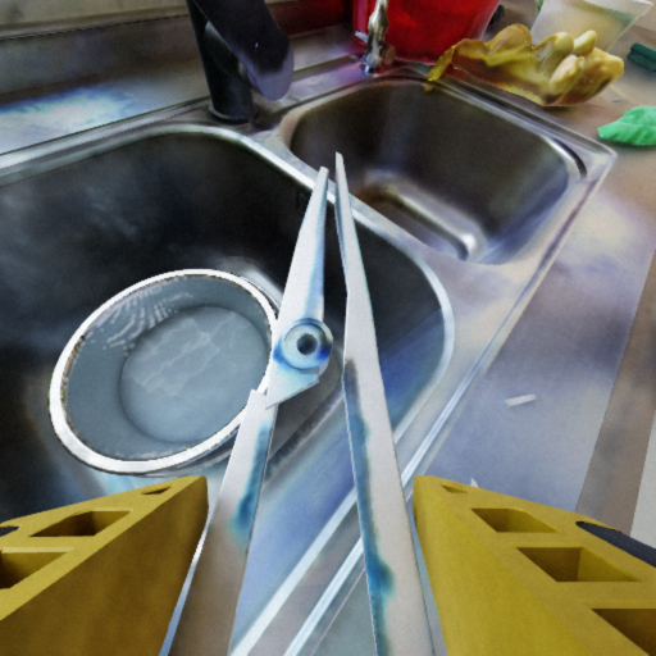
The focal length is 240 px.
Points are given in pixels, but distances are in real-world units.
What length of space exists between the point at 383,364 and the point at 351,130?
1.153ft

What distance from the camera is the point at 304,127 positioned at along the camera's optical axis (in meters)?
0.30

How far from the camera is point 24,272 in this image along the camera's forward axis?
0.733 feet

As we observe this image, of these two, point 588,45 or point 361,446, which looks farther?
point 588,45

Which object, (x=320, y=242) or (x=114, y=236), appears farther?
(x=114, y=236)

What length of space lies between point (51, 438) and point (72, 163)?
0.27 meters

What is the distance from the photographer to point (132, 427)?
0.23m

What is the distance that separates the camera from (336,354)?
329 millimetres

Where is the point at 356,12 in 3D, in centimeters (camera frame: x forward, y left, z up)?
(37.3, -4.5, 49.7)

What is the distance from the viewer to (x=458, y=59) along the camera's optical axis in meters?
0.35

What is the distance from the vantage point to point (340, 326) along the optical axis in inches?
12.70

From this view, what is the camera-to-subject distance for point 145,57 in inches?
11.42

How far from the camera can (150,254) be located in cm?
29.4

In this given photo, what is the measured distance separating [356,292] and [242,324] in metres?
0.22

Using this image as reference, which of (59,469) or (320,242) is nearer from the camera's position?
(320,242)

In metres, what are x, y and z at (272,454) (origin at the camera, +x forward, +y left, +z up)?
(0.269, 0.063, -0.143)

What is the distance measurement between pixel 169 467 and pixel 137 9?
511mm
